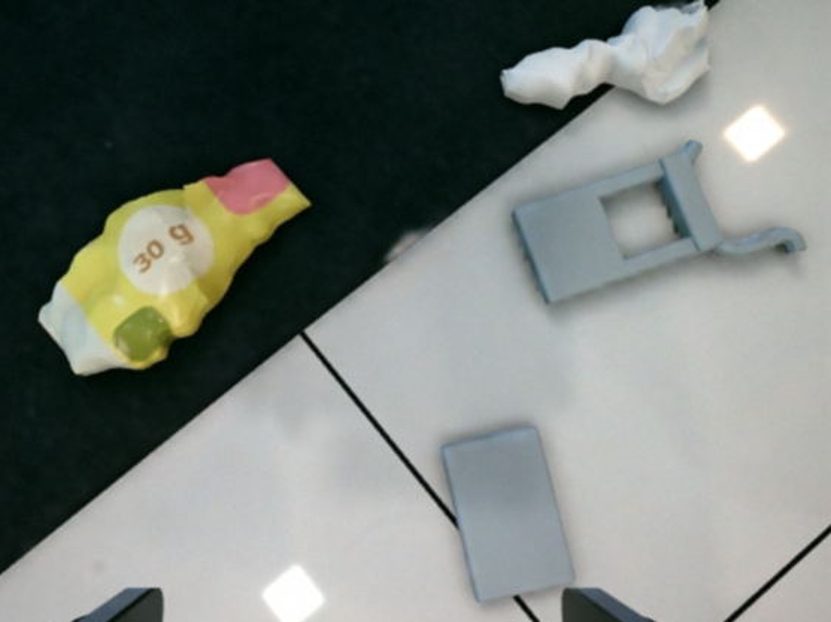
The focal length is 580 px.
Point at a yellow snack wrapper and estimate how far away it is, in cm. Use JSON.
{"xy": [196, 243], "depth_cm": 26.8}
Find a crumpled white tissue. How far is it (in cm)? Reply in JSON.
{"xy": [634, 63], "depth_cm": 28.3}
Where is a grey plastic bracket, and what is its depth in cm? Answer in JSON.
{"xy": [575, 236], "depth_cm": 28.2}
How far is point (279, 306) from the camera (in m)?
0.29
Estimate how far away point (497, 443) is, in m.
0.28
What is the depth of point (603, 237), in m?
0.28
